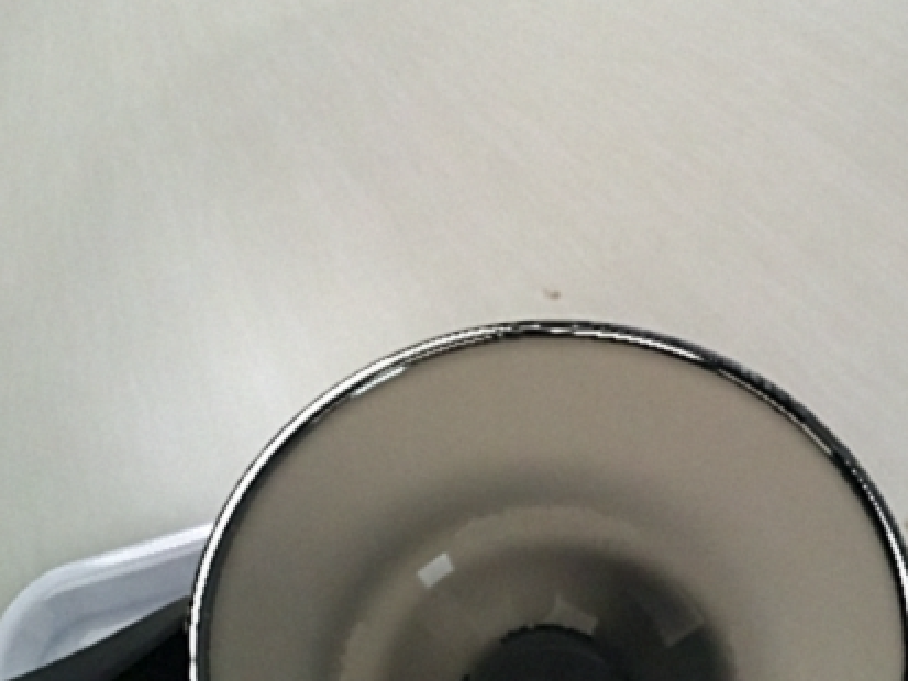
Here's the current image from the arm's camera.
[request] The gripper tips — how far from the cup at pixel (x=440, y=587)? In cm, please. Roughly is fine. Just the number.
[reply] 3
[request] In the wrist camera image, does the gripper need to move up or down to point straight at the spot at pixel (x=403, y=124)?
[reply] up
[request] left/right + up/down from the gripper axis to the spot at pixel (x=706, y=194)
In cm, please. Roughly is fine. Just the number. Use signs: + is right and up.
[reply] 6, 7
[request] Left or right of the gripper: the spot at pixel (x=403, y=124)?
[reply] left
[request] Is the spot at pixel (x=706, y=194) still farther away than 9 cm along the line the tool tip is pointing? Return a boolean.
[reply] True
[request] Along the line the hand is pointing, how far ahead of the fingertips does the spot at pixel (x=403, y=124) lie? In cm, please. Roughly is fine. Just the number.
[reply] 17
